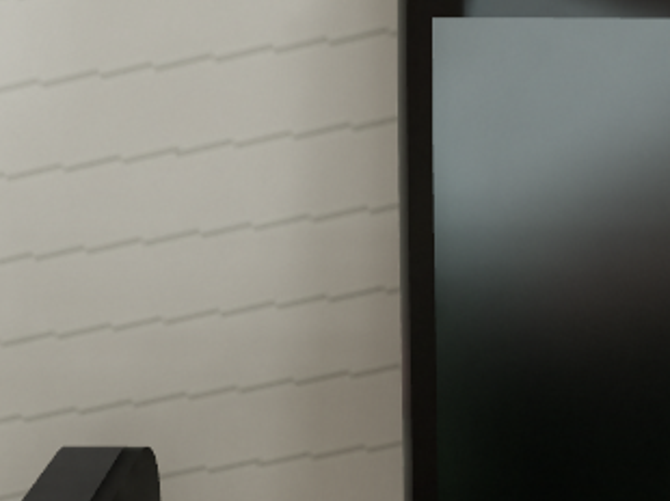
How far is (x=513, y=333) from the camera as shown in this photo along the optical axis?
0.268 feet

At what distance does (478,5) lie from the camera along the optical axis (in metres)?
0.081

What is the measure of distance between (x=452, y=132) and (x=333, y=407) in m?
0.055

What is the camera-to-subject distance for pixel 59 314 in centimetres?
13.1

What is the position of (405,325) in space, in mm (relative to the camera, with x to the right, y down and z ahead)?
(4, 5, 84)

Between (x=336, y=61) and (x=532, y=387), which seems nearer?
(x=532, y=387)

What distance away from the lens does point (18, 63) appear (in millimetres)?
125

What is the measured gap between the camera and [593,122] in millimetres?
81

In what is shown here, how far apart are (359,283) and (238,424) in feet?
0.062

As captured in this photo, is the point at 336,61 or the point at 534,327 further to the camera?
the point at 336,61

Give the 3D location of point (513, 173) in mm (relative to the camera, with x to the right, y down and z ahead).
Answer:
(11, -5, 81)

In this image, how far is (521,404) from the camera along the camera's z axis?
0.269 feet

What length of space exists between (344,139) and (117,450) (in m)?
0.035

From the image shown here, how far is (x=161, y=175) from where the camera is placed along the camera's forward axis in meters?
0.126

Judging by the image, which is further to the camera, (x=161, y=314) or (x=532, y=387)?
(x=161, y=314)

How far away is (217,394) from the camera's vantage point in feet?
0.432
